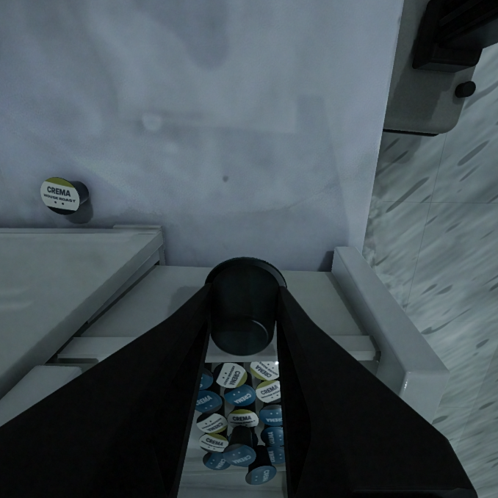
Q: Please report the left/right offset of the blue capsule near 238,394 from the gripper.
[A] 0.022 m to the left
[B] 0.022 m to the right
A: [A] 0.022 m to the left
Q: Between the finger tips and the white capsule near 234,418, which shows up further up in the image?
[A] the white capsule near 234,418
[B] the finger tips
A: [B] the finger tips
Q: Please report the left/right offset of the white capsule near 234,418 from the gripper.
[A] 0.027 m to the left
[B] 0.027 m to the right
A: [A] 0.027 m to the left
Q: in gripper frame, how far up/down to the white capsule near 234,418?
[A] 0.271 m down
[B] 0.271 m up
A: [A] 0.271 m down
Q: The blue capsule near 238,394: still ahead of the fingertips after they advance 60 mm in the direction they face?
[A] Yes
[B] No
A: [A] Yes
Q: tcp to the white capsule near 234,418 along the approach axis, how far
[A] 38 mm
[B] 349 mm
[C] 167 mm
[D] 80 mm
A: [D] 80 mm
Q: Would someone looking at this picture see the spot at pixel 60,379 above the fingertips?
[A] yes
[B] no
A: [B] no
